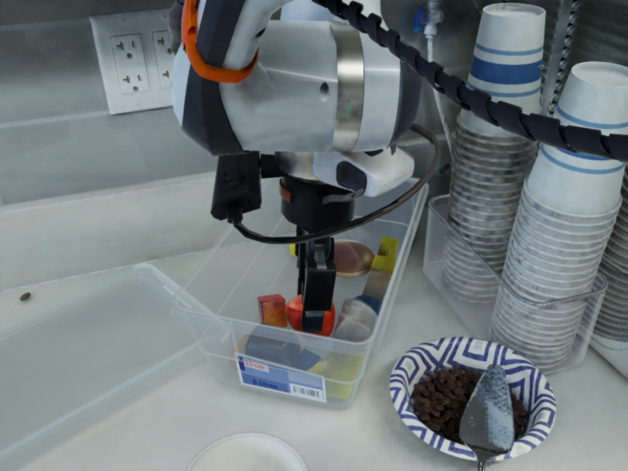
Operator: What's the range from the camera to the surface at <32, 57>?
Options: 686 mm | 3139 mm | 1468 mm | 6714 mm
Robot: 686 mm
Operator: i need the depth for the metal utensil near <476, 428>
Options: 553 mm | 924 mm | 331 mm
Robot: 553 mm
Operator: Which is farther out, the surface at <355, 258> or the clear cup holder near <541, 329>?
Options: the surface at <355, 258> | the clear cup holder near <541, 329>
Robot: the surface at <355, 258>
